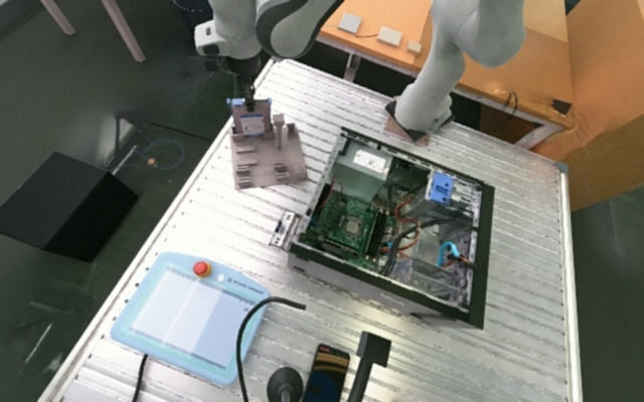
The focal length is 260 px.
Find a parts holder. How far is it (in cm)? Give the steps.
Location: (276, 153)
Opposite edges: (231, 155), (301, 146)
Size in the image = √((301 − 231)² + (155 − 146)²) = 71 px
True size ≈ 22.1 cm
Depth = focal length × true size ÷ size in the image = 260 × 22.1 ÷ 71 = 80.9 cm
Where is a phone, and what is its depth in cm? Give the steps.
Location: (325, 365)
Opposite edges: (310, 371), (344, 381)
Size in the image = √((344 − 310)² + (381 − 371)²) = 35 px
True size ≈ 8.3 cm
Depth = focal length × true size ÷ size in the image = 260 × 8.3 ÷ 35 = 61.7 cm
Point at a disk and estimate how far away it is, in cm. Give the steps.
Location: (252, 120)
Opposite edges: (233, 119), (270, 118)
Size in the image = √((270 − 233)² + (119 − 118)²) = 37 px
True size ≈ 10.4 cm
Depth = focal length × true size ÷ size in the image = 260 × 10.4 ÷ 37 = 73.1 cm
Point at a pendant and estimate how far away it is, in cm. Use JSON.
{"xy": [192, 291], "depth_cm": 60.9}
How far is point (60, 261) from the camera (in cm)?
129.7
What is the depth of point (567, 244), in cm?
86.7
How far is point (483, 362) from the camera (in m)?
0.680
